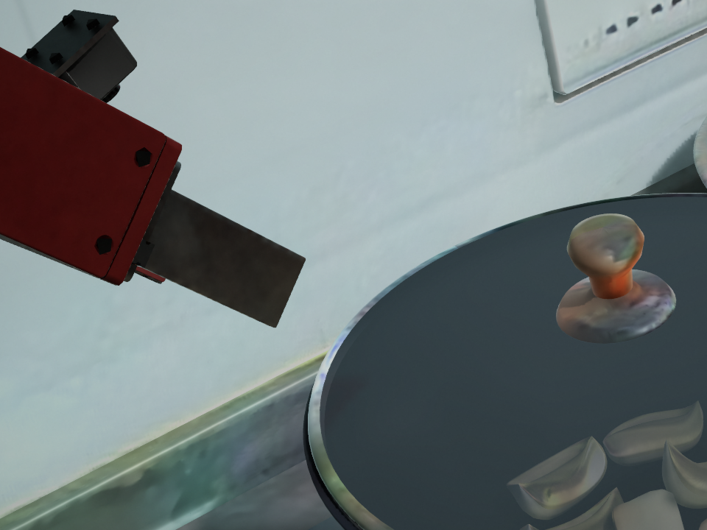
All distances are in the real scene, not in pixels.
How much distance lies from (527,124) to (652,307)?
379mm

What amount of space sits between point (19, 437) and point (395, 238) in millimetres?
285

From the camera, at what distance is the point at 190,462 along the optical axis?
110.7 cm

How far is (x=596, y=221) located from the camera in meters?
0.811

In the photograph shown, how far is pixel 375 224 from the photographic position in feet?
3.723

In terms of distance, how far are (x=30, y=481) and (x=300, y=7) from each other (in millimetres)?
347

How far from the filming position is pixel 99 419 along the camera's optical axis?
3.537 feet

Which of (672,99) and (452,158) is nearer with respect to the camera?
(452,158)

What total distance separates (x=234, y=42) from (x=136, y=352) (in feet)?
0.685

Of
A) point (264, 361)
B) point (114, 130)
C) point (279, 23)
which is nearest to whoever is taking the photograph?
point (114, 130)

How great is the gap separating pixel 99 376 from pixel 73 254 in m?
0.637

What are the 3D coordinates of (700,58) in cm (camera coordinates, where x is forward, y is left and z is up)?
(122.7, -25.6, 15.3)

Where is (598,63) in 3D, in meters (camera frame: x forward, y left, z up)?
(1.169, -0.172, 0.141)

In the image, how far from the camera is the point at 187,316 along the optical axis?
1.085m

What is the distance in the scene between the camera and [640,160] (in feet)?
4.038

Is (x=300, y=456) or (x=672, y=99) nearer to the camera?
(x=300, y=456)

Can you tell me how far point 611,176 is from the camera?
1.222 meters

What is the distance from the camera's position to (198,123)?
1.045 meters

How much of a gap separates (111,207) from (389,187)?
2.271 ft

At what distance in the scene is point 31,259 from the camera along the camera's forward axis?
40.12 inches

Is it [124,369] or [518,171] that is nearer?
[124,369]

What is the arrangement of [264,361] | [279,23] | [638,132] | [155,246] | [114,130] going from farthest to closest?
1. [638,132]
2. [264,361]
3. [279,23]
4. [155,246]
5. [114,130]

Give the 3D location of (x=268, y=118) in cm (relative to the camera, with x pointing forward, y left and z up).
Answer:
(106.8, 5.4, 9.3)
